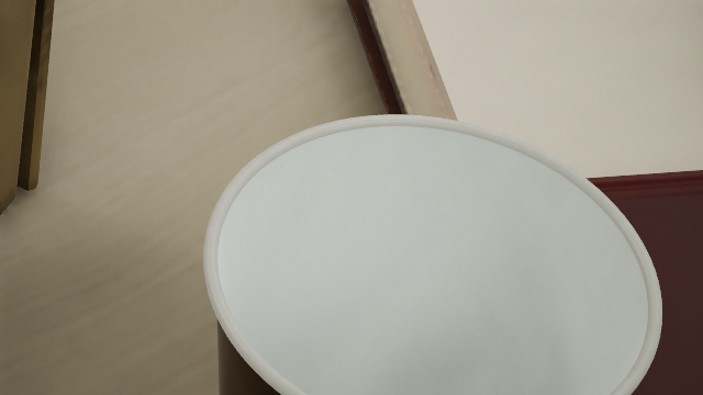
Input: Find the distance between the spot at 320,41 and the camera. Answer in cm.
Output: 72.9
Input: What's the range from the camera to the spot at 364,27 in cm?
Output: 73.1
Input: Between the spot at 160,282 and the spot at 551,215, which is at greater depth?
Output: spot at 160,282
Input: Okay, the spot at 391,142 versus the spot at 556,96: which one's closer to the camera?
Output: spot at 391,142
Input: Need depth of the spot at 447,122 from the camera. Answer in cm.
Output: 55.0
